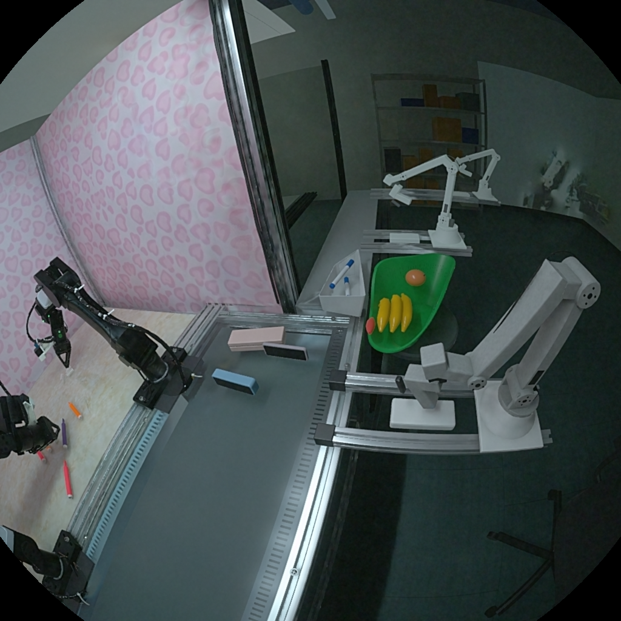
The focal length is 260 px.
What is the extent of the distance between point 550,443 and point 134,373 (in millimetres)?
1024

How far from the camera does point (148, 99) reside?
0.44m

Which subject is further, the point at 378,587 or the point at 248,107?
the point at 378,587

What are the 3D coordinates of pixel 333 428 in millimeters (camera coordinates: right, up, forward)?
(40, -206, 430)

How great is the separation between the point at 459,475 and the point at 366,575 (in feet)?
1.94

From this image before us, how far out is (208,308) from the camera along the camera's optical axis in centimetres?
83.9

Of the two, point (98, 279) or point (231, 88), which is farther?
point (98, 279)

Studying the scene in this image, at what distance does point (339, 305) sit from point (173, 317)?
576 millimetres

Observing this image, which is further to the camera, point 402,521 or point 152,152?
point 402,521

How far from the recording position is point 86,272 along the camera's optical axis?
3.104 ft

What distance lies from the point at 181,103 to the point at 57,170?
755 millimetres

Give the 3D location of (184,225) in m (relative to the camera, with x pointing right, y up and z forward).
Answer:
(-0.370, 0.247, 0.687)

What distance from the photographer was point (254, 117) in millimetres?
479

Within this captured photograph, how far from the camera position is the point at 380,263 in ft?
2.38

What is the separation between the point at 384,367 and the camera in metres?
0.76

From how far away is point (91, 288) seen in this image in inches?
38.67

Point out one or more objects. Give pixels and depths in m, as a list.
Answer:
- toy bananas [402,310]: 0.634 m
- pink pencil box [238,336]: 0.657 m
- blue board eraser [246,386]: 0.527 m

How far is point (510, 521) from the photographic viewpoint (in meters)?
0.64
